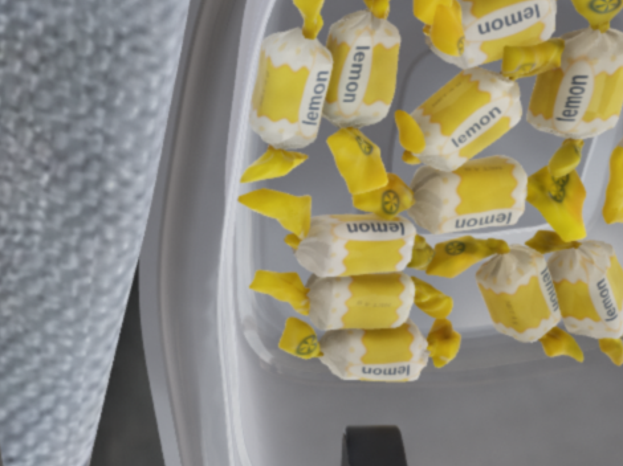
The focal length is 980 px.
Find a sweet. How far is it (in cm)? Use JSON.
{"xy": [313, 246], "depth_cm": 22.3}
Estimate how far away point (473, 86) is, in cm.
21.3
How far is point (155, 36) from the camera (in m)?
0.198
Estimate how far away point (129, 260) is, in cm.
21.4
